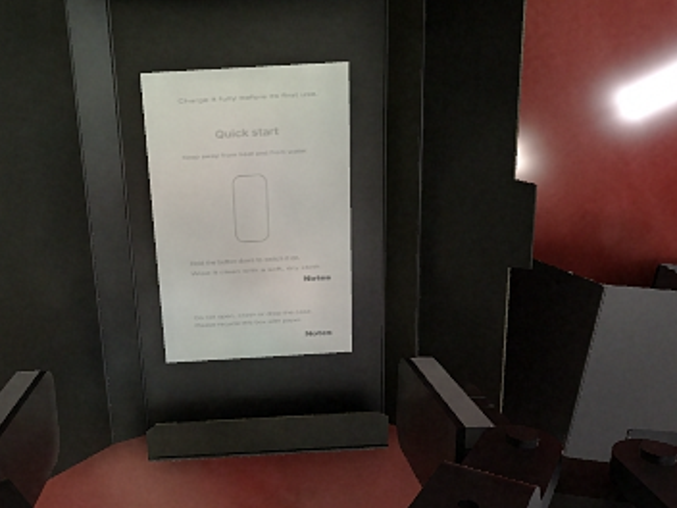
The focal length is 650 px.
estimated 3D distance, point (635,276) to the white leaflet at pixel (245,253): 0.149 metres
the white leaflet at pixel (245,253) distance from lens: 0.233 metres
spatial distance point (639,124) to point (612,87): 0.017 metres
